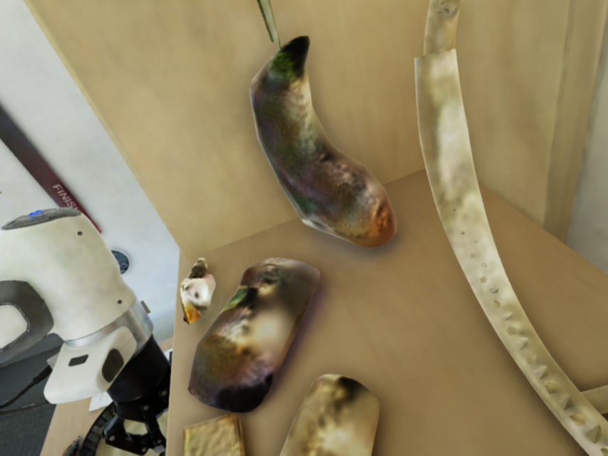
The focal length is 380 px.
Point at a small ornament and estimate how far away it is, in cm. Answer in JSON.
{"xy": [192, 288], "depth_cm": 23.6}
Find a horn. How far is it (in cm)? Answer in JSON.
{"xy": [365, 207], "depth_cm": 22.0}
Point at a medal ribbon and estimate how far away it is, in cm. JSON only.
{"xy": [3, 125], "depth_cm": 68.3}
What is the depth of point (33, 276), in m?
0.369
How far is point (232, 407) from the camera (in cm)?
18.5
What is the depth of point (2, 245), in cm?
36.2
